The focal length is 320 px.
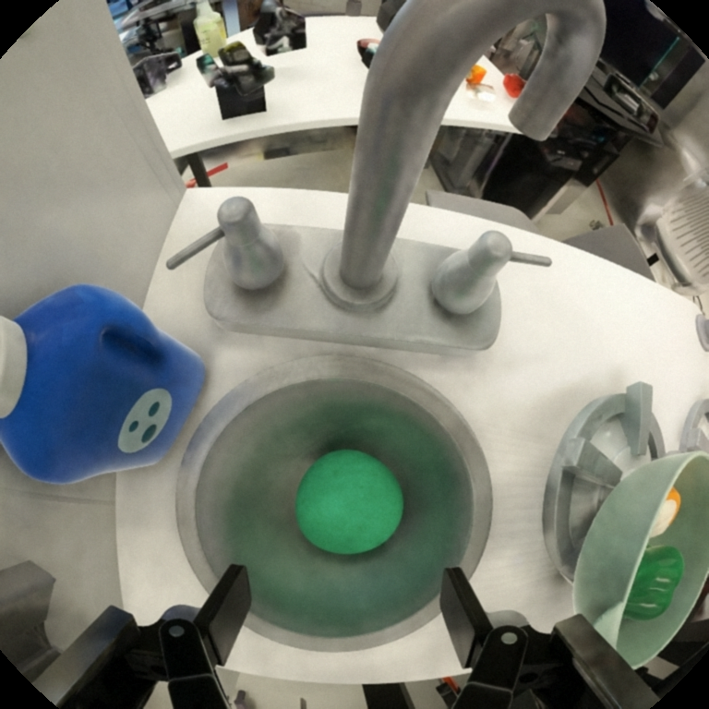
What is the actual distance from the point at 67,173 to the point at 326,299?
0.433 feet

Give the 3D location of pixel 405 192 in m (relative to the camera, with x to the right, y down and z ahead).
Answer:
(0.014, -0.045, 0.080)

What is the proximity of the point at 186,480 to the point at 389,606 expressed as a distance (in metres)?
0.13

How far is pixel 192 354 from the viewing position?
13.3 centimetres

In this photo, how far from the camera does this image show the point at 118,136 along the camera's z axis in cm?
9.4

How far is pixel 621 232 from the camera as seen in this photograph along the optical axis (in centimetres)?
35.8

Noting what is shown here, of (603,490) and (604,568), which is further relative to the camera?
(603,490)

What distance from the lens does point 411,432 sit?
180 millimetres

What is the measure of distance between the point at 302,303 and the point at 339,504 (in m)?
0.10

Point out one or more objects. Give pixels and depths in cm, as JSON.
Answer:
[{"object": "tap spout", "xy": [424, 71], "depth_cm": 4.2}, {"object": "tap knob", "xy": [457, 290], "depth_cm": 13.1}, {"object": "green ball", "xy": [368, 503], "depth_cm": 14.9}, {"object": "blue detergent bottle", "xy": [87, 366], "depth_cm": 6.3}]

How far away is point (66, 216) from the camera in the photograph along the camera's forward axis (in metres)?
0.08

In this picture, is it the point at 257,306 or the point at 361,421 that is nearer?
the point at 257,306

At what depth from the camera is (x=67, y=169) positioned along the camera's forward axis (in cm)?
7.3

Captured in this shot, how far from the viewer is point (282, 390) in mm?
154

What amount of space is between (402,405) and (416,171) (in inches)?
4.81

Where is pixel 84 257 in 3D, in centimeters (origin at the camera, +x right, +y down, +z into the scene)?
(-11.7, -4.2, 9.8)

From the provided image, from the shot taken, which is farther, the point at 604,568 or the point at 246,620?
the point at 246,620

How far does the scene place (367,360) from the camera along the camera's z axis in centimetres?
15.6
